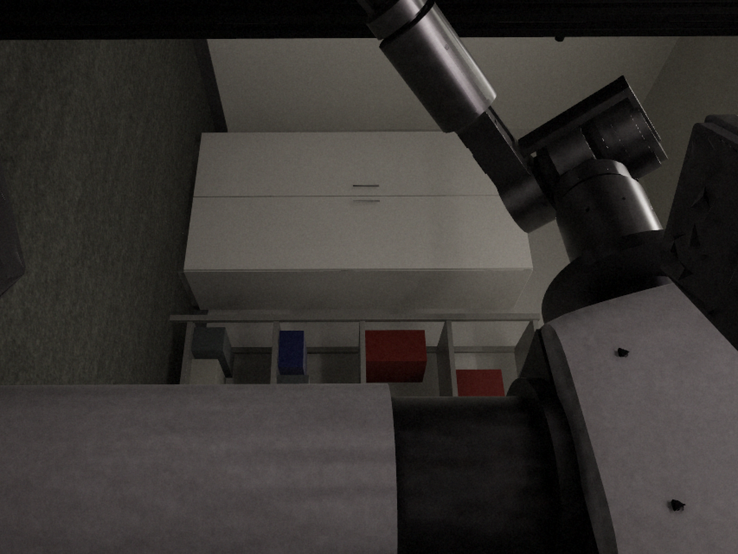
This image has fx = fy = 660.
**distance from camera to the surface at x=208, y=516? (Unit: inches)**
16.2in

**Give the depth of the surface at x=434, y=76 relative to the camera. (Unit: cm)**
69.6cm

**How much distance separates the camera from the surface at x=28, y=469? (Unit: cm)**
41.7cm

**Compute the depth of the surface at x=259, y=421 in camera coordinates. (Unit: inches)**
17.5in

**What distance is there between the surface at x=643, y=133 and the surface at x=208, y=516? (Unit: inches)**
22.6in

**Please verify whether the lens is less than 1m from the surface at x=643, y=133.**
yep

